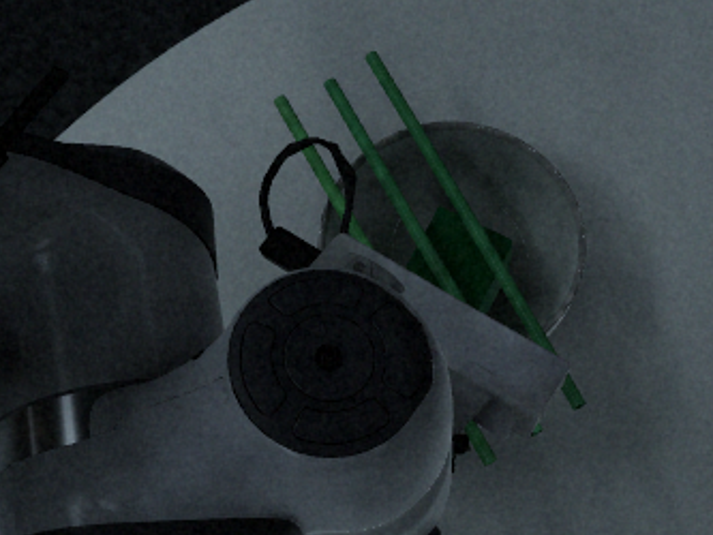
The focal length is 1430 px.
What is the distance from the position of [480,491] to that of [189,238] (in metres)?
0.338

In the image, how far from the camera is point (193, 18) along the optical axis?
5.976 feet

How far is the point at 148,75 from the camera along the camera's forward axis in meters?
0.958

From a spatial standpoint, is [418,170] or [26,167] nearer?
[26,167]

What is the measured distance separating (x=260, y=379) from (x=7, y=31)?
1.440m

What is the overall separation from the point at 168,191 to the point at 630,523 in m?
0.396

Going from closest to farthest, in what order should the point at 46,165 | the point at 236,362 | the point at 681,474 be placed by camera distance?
the point at 236,362, the point at 46,165, the point at 681,474

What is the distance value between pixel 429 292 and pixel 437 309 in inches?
0.43

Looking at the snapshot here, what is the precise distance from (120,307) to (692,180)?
483mm

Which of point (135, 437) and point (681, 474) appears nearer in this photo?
point (135, 437)

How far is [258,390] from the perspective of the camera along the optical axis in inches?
19.20

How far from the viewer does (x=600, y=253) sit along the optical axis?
0.894 meters

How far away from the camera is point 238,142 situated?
0.936m

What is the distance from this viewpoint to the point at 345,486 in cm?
50.2

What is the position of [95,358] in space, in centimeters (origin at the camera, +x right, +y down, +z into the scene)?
(-9.5, 3.3, 53.0)

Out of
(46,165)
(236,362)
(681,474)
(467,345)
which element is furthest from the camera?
(681,474)

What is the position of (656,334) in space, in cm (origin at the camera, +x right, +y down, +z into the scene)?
(18.5, 4.2, 87.3)

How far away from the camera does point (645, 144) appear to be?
0.919 meters

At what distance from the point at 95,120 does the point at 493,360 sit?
387 millimetres

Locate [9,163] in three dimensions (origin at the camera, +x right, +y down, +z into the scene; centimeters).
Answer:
(-12.2, -3.7, 51.5)

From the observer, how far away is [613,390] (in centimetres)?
86.2

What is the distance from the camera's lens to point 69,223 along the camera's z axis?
543 millimetres
